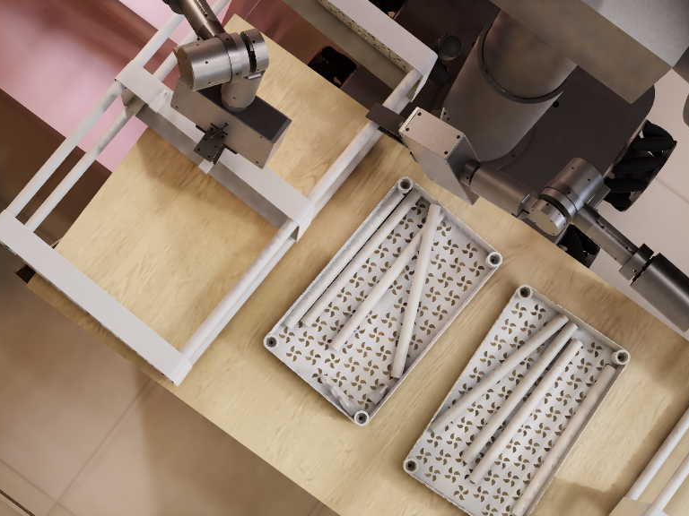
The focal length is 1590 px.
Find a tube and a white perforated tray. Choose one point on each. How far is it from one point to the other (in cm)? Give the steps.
Tube: pixel (485, 436), depth ≈ 236.2 cm
White perforated tray: pixel (463, 237), depth ≈ 240.7 cm
Gap in the image plane ≈ 29.7 cm
Depth gap = 240.7 - 236.2 = 4.5 cm
Straight-line distance = √(gap in the image plane² + depth gap²) = √(29.7² + 4.5²) = 30.0 cm
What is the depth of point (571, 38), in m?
1.939
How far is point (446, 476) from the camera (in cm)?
237.4
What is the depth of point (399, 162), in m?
2.419
